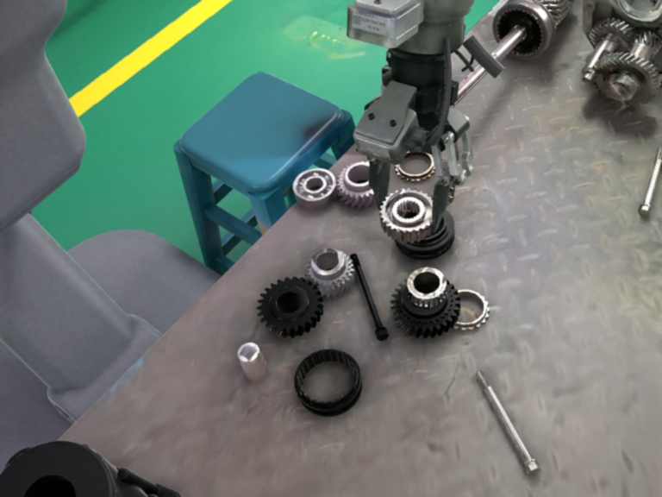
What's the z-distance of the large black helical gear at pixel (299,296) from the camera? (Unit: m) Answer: 0.825 m
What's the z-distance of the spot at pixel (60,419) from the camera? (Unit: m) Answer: 1.350 m
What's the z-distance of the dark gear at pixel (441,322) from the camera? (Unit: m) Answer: 0.790 m
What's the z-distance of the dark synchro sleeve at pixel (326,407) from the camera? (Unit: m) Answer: 0.757 m
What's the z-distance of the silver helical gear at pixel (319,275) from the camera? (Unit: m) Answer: 0.840 m
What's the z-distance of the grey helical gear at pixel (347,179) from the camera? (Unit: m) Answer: 0.919 m
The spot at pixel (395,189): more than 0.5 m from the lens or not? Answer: yes
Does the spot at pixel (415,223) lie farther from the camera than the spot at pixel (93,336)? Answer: no
